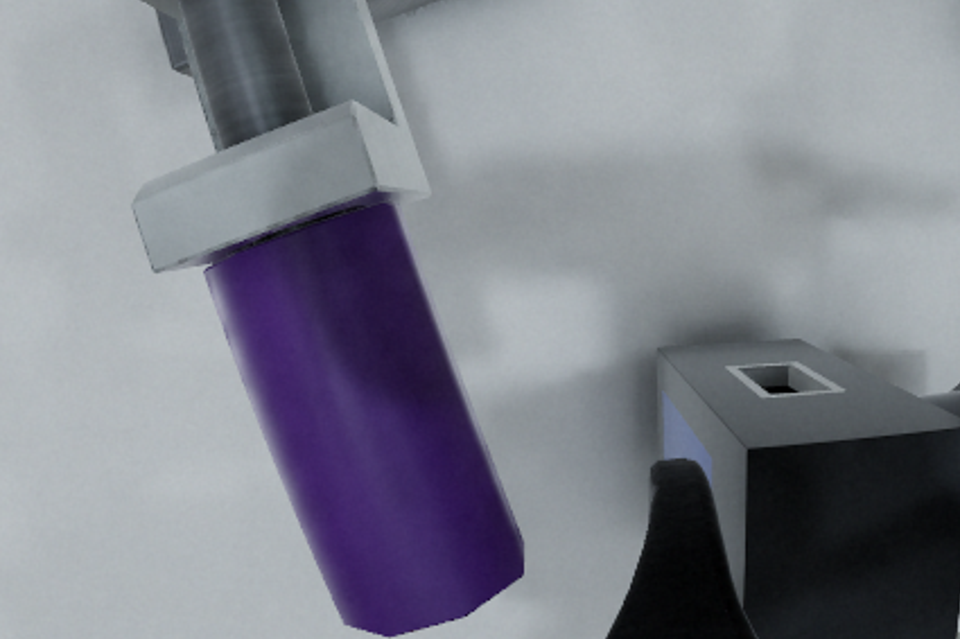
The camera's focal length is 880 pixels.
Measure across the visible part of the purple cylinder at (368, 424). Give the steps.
Real span ≈ 1.7 cm
Edge pixels: (273, 459), (467, 388)
Span in the image = √((467 − 273)² + (459 − 388)²) = 207 px
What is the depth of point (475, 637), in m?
0.201
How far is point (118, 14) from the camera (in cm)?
19.4
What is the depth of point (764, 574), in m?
0.111
